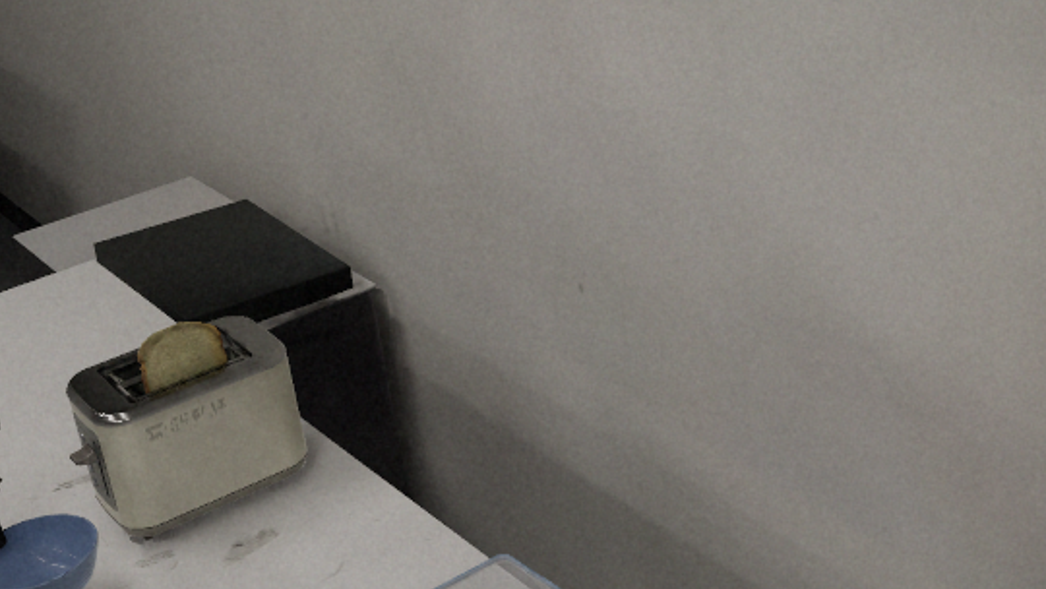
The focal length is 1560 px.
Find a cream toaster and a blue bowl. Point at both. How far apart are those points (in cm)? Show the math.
Cream toaster: at (136, 460), depth ≈ 184.0 cm
Blue bowl: at (28, 574), depth ≈ 170.3 cm
Offset in the image plane ≈ 13.0 cm
Depth offset = 184.0 - 170.3 = 13.7 cm
Straight-line distance = √(offset in the image plane² + depth offset²) = √(13.0² + 13.7²) = 18.9 cm
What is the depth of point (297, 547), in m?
1.857
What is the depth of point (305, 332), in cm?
276.4
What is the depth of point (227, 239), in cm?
295.0
